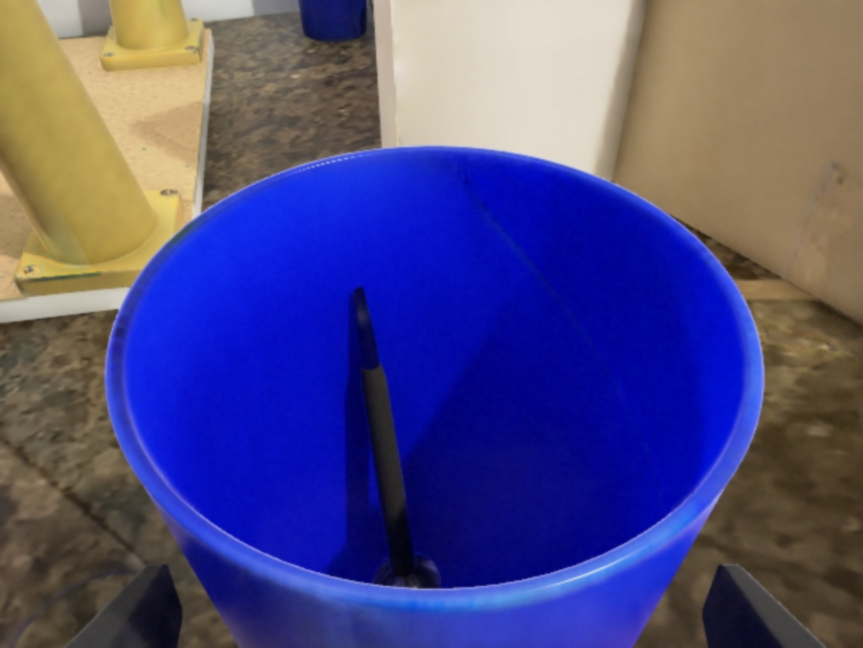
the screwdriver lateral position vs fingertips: Left: 8 millimetres
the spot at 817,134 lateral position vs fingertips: Right: 151 millimetres
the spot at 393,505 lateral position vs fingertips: Left: 9 millimetres
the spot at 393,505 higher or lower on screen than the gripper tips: Higher
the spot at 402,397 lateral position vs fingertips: Left: 7 millimetres
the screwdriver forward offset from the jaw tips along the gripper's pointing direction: 13 millimetres
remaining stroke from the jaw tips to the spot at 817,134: 203 millimetres
